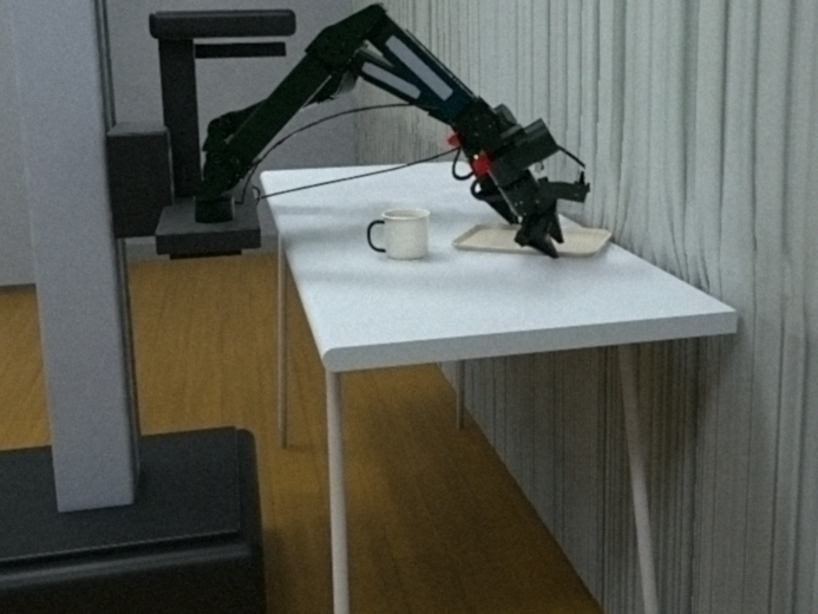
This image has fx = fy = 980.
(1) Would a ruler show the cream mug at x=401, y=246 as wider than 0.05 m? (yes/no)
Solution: yes
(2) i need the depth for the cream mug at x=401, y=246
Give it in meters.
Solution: 1.60
